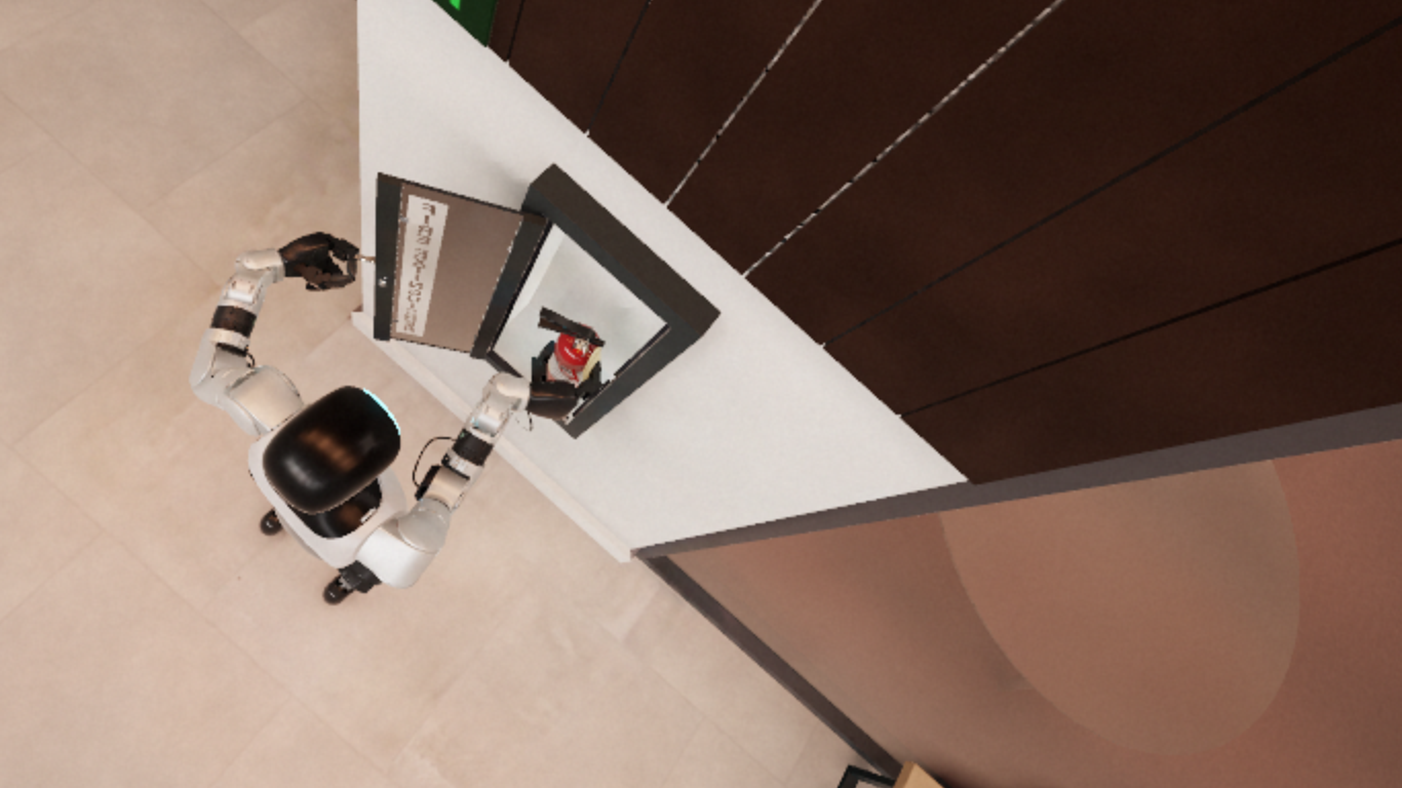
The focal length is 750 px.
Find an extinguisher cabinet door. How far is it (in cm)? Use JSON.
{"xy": [417, 292], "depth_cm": 126.3}
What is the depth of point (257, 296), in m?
1.189
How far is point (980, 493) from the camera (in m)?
0.950
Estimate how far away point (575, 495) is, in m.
2.050
